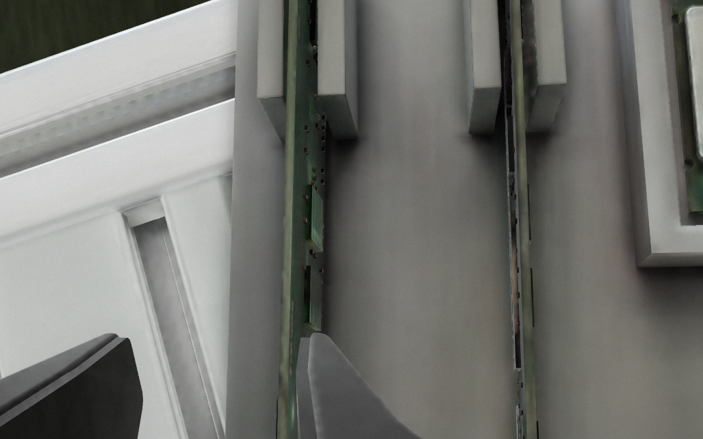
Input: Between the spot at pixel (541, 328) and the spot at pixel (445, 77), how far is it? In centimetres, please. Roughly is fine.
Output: 5
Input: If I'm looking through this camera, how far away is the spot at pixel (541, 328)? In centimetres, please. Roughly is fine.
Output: 17
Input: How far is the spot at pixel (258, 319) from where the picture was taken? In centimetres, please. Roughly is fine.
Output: 17
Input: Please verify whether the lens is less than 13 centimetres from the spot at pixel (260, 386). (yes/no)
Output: No.
